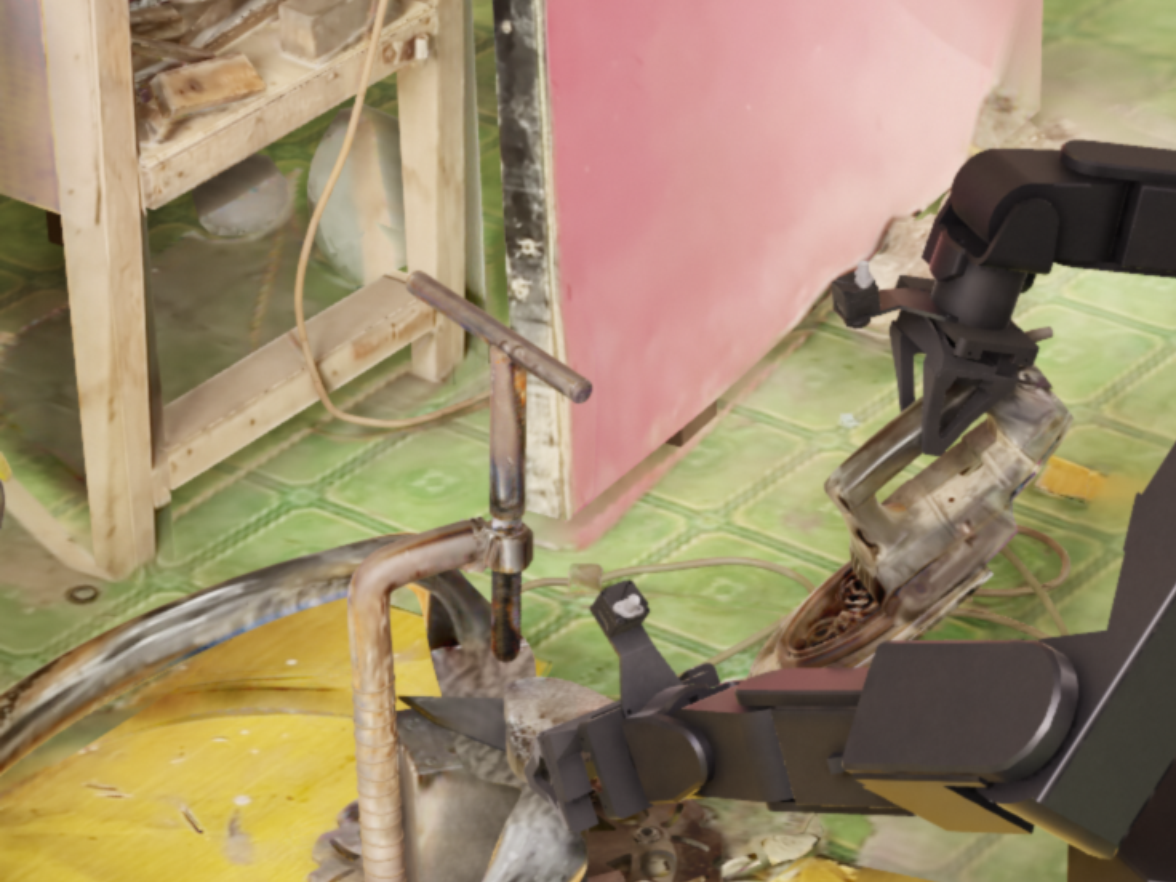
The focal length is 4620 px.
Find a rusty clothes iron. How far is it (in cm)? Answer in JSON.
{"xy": [967, 500], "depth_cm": 318.9}
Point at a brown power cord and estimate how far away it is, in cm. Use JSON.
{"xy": [586, 575], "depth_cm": 348.6}
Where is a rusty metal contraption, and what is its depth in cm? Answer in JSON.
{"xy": [428, 817], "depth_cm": 306.5}
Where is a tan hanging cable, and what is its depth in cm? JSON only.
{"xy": [300, 271], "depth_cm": 355.4}
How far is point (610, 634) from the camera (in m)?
2.895
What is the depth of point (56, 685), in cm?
322.8
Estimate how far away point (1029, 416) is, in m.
3.182
